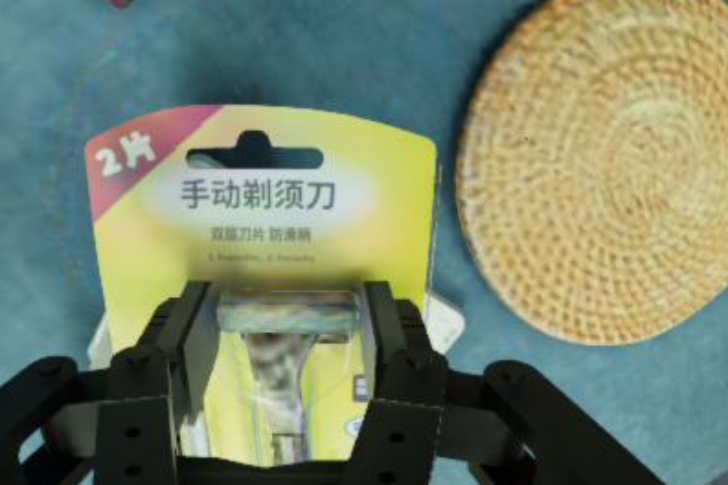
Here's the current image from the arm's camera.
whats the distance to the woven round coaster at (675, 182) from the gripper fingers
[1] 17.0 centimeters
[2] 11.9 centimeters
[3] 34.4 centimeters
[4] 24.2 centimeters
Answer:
1
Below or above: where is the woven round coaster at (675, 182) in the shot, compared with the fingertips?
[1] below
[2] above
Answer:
2
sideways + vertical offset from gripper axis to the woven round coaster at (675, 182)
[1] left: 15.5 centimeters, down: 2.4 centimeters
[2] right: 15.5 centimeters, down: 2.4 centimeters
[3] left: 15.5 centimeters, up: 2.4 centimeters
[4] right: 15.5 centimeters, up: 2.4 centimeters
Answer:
4
